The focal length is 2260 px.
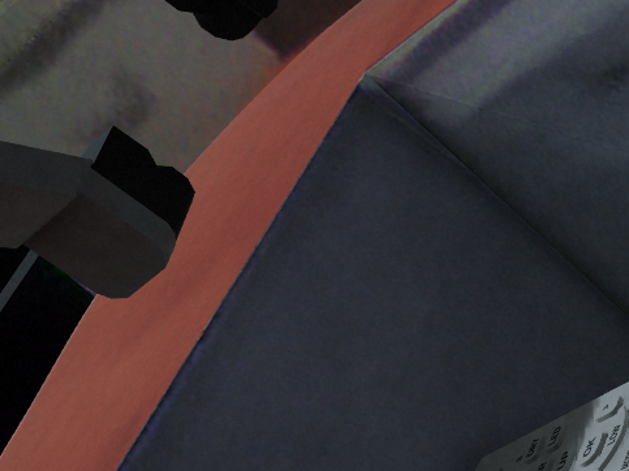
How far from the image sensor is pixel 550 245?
626mm

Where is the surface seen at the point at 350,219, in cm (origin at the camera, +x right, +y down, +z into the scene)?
(0.9, -0.4, 58.7)

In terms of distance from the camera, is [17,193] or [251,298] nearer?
[17,193]

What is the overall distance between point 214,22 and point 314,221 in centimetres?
20.4

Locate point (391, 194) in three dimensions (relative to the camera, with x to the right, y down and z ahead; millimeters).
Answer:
(20, -11, 600)

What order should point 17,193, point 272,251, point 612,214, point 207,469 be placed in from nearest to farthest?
point 17,193 < point 207,469 < point 272,251 < point 612,214

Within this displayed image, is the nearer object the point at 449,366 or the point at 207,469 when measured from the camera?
the point at 207,469

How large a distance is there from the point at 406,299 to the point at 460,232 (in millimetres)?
32

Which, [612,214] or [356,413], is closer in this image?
[356,413]

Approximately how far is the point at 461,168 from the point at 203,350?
112 millimetres

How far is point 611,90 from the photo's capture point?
0.582 metres

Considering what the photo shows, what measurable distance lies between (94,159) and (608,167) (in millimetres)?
289

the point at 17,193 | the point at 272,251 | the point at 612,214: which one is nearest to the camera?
the point at 17,193

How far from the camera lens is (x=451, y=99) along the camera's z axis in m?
0.607

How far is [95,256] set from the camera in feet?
1.107

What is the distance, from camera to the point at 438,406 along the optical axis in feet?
1.889

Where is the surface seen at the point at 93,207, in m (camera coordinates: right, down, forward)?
(-0.032, -0.004, 0.329)

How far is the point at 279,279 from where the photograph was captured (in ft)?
1.852

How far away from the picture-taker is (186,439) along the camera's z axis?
0.527 meters

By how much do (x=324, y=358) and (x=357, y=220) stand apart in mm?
44

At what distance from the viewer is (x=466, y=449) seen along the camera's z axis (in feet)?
1.886

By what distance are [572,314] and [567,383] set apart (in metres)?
0.022

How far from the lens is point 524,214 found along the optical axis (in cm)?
62.3
